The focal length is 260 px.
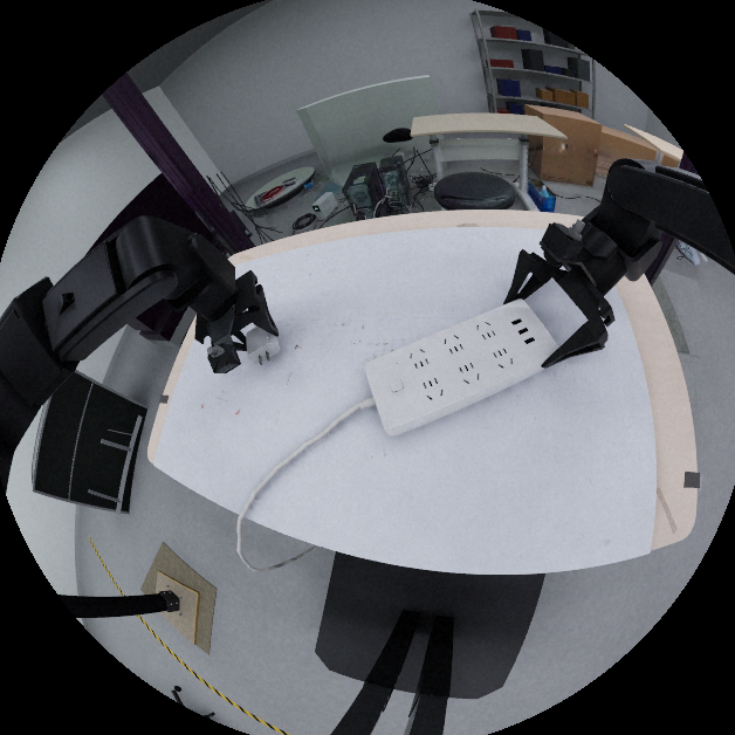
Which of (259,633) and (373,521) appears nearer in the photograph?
(373,521)

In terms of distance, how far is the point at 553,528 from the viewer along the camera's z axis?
18.5 cm

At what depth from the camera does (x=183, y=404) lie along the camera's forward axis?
1.369 feet

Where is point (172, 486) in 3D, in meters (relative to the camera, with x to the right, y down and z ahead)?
(-1.220, 0.739, 1.222)

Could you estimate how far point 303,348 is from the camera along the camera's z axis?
377mm

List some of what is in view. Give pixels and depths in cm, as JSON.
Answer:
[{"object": "white usb charger plug", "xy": [255, 345], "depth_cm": 35.8}, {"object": "blue carton", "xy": [545, 196], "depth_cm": 118.3}, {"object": "computer", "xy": [389, 179], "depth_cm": 148.5}, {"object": "white power strip cord", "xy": [280, 466], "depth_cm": 29.3}]

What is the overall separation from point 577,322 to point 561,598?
1.03m

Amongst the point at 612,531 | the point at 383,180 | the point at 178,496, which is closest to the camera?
the point at 612,531

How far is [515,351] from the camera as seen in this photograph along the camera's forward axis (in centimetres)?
25.3

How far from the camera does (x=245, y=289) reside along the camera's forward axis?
0.30 m

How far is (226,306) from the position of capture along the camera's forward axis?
0.28m

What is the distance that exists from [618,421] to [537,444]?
114 mm

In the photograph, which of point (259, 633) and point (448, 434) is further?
point (259, 633)

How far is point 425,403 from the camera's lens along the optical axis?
260mm

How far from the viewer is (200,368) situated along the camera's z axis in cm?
44.2

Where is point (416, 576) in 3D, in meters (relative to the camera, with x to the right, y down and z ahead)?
(0.131, 0.563, 0.549)

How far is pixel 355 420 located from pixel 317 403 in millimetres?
58

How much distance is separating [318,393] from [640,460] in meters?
0.41
